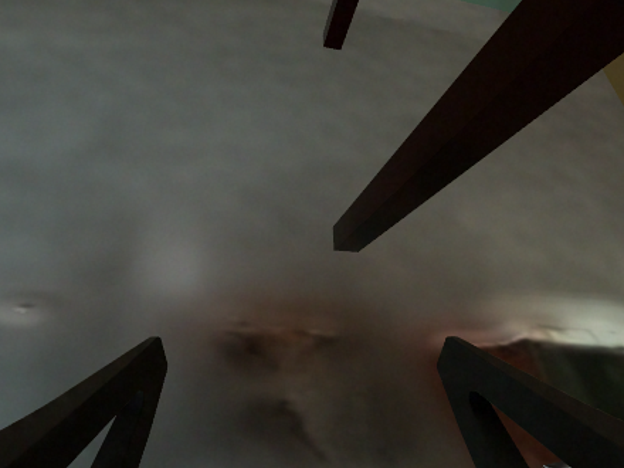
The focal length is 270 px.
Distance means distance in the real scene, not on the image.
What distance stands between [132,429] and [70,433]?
0.96 inches

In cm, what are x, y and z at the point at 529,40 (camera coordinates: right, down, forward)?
(12.4, -11.3, 18.5)

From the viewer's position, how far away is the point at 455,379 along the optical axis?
0.084m

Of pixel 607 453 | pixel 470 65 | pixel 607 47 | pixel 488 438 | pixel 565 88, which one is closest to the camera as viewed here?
pixel 607 453

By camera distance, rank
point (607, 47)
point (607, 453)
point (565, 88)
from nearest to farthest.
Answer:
point (607, 453) < point (607, 47) < point (565, 88)

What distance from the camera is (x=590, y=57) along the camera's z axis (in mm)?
184

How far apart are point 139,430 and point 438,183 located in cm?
30.6

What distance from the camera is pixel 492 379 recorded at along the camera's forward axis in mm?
70

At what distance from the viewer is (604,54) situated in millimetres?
183

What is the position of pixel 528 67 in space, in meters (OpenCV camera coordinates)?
(0.123, -0.098, 0.185)

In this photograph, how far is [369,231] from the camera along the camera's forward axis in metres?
0.407

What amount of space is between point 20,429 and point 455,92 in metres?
0.293

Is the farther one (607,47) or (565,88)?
(565,88)

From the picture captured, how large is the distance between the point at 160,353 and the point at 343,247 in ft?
1.309

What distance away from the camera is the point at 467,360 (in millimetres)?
79

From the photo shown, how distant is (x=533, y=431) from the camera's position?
0.060 meters

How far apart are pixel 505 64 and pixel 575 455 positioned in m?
0.221

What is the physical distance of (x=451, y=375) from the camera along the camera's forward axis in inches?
3.38

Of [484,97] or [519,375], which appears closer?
[519,375]

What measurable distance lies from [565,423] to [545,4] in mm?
222

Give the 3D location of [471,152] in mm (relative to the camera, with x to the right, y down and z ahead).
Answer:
(129, -67, 256)

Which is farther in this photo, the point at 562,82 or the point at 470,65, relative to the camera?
the point at 470,65

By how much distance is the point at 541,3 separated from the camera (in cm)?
18.2
